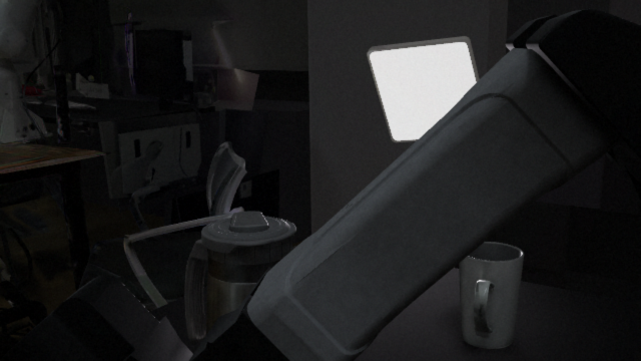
Depth reading at the white mug seen at (478, 290)? I'd say 0.807 meters.
Work out whether the point at (584, 147) or the flask lid seen at (228, 236) is the more distant one. The flask lid seen at (228, 236), I'd say.
Is it more than 2 meters from the camera to the point at (476, 332)? Return a boolean. false
Which object lies further away from the lens, the point at (211, 273) or the point at (288, 279)? The point at (211, 273), I'd say.
Where along the depth axis is the point at (468, 308), counting from the camera? Around 0.862 meters.
What's the range from the camera to the point at (387, 288)? Somewhere near 0.311 meters.
What's the range from the camera to the point at (357, 241)? The point at (357, 241) sits about 0.308 meters away.
